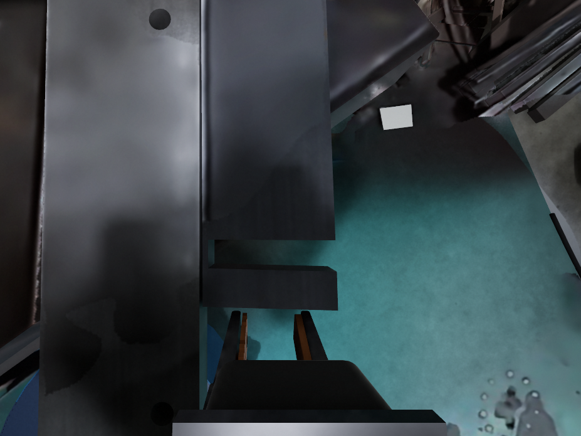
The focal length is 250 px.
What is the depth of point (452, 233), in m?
0.87
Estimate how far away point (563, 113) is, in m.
0.89
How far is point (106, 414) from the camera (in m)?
0.10
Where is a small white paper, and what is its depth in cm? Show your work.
Pixel: (404, 113)
Edges: (381, 119), (411, 115)
Span in the image = sqrt((411 - 381)^2 + (119 - 115)^2) = 30 px
Real span: about 10.6 cm
Distance = focal length * real span / span in the image = 250 * 10.6 / 30 = 88.3 cm
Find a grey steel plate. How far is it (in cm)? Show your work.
Pixel: (270, 18)
Edges: (201, 143), (331, 142)
Span in the image = sqrt((331 - 201)^2 + (143 - 142)^2) = 130 px
Real span: about 5.5 cm
Distance = focal length * real span / span in the image = 250 * 5.5 / 130 = 10.6 cm
